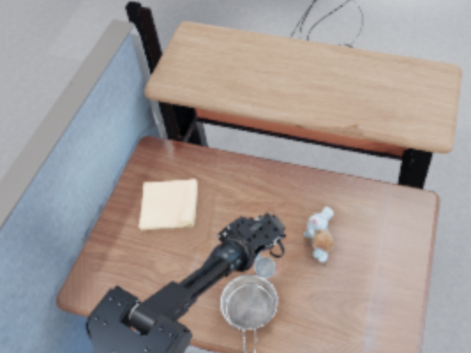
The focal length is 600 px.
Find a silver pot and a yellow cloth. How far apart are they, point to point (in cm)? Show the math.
Silver pot: pixel (246, 293), depth ≈ 105.7 cm
Yellow cloth: pixel (177, 202), depth ≈ 117.1 cm
Offset in the image plane ≈ 20.6 cm
Depth offset = 117.1 - 105.7 = 11.4 cm
Total distance = sqrt(offset in the image plane^2 + depth offset^2) = sqrt(20.6^2 + 11.4^2) = 23.5 cm
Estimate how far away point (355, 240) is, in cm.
111.6
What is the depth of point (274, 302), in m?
1.04
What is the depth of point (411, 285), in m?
1.06
